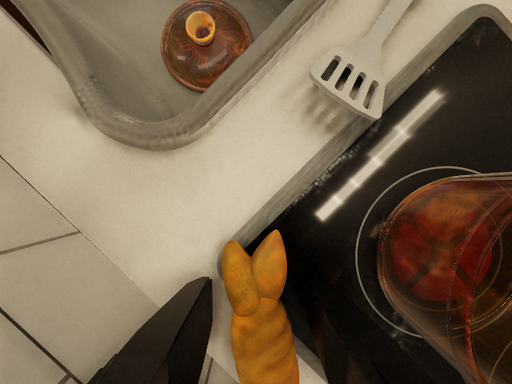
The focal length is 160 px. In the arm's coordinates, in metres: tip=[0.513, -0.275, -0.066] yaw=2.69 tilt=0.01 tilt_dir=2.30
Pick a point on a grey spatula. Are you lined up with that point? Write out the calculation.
Grey spatula: at (370, 55)
Going straight down, the gripper lands at: (260, 296)
Error right in the picture ≈ 0.056 m
Error up in the picture ≈ 0.121 m
Picture right, in the arm's axes = (cos(yaw), sin(yaw)) = (cos(2.69), sin(2.69)) = (-0.900, 0.436)
Picture up, in the arm's axes = (-sin(yaw), cos(yaw)) = (-0.436, -0.900)
Move = error right * picture right + error up * picture up = 0.056 * (-0.900, 0.436) + 0.121 * (-0.436, -0.900) = (-0.103, -0.084) m
Goal = tip + move = (0.513, -0.275) + (-0.103, -0.084) = (0.410, -0.359) m
Distance to move = sqrt((-0.103)^2 + (-0.084)^2) = 0.133 m
Lined up (within 0.02 m)? 0.133 >= 0.02, so no
